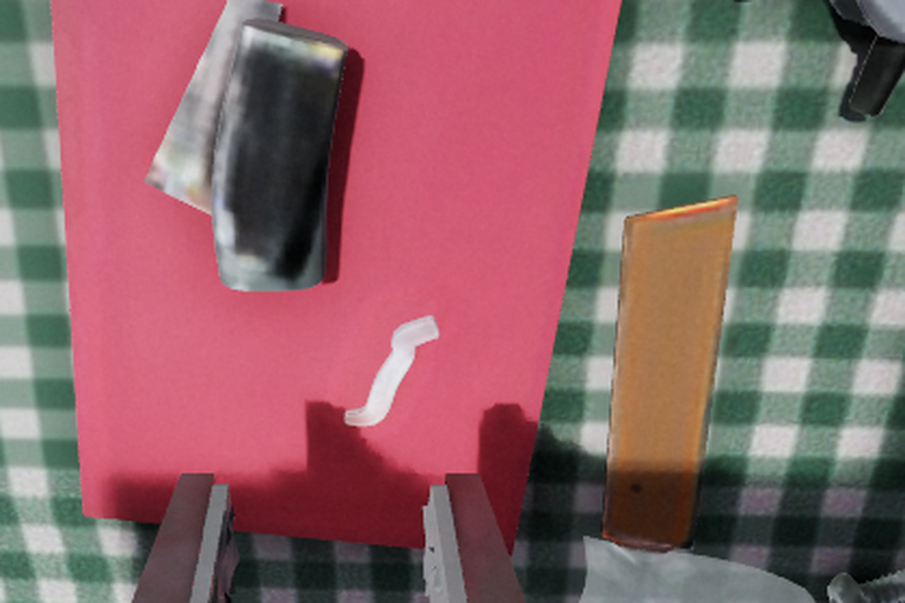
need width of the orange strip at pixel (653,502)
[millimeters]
Roughly 19 mm.
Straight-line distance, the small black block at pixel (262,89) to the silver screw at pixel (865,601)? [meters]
Roughly 0.157 m.
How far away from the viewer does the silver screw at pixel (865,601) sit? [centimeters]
Roughly 20.5 cm.
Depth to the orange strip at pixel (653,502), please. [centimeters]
Roughly 20.6 cm.
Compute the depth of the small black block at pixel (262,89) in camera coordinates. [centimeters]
Roughly 15.1 cm.
